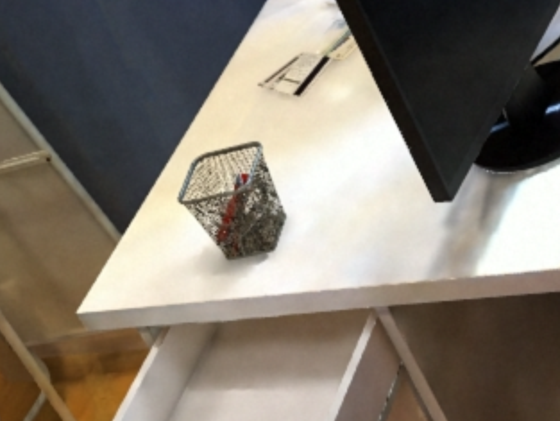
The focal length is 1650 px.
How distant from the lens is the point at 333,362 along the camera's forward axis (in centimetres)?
203.5

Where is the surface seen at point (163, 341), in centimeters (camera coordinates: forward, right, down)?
(209.5, -14.8, 16.6)

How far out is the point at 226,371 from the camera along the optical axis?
211.5 cm

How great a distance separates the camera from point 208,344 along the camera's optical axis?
7.147 feet

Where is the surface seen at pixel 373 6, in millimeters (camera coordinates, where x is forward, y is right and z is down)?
(1641, 92, -202)

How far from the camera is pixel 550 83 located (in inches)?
79.61

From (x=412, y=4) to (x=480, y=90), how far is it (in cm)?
15.6

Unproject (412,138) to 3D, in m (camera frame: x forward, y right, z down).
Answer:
(1.707, 0.136, -0.074)

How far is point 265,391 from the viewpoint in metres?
2.048

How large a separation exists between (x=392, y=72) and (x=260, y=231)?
1.299 feet

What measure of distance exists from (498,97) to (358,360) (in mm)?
338

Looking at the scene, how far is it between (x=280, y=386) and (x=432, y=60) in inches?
20.25

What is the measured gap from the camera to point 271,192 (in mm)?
2025

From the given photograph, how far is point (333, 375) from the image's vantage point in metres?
2.015

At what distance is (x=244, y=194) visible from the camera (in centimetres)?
202.8

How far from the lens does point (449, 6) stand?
69.43 inches
